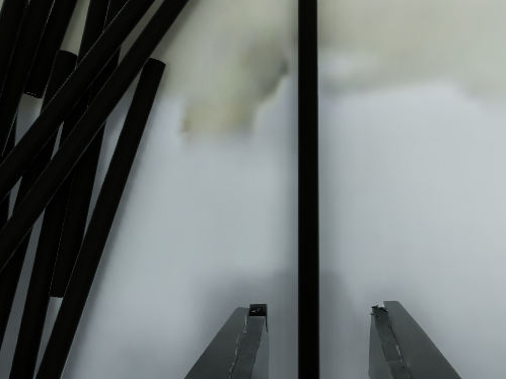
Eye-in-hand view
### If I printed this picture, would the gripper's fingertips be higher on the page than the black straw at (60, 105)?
no

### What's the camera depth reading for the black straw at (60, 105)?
11.0cm

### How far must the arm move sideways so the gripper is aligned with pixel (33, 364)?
left 5.3cm

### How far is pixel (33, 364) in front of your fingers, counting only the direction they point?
0.5cm

